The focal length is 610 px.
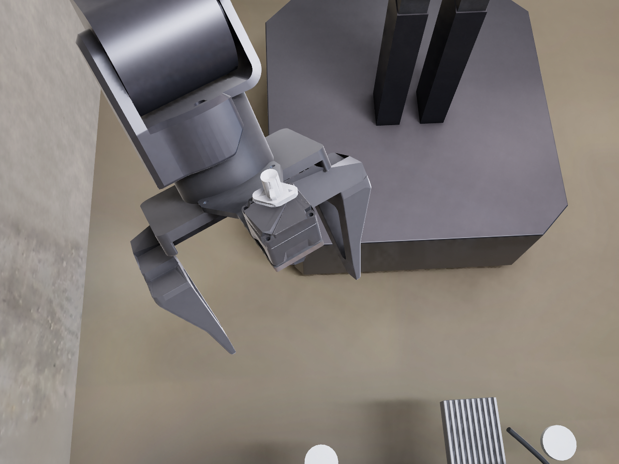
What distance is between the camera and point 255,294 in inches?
56.31

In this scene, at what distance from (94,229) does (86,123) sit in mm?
263

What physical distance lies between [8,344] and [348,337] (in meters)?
0.699

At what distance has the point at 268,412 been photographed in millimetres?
1340

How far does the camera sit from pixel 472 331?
1.398m

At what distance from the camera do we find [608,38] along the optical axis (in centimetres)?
166.7

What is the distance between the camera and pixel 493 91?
132.6 cm

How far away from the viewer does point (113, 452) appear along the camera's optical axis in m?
1.314

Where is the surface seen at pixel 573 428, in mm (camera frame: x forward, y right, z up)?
(1325, 575, -428)

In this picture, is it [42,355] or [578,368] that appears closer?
[42,355]

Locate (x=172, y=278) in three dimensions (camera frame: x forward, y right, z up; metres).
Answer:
(0.331, -0.074, -0.025)

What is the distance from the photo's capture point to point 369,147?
1.282 metres

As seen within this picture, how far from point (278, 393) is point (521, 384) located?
541mm

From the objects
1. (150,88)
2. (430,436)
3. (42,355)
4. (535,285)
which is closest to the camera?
(150,88)

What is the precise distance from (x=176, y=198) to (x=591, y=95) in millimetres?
1542

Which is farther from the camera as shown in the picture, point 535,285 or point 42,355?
point 535,285

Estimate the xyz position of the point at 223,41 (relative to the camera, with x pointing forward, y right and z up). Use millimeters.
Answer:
(295, -42, 93)

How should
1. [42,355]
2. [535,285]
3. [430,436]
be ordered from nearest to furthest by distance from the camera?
1. [42,355]
2. [430,436]
3. [535,285]

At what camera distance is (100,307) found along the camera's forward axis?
1.422m

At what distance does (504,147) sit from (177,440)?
0.940m

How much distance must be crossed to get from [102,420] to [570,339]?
1.065m

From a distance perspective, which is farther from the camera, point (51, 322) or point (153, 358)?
point (153, 358)

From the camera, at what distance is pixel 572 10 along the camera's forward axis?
1.699m
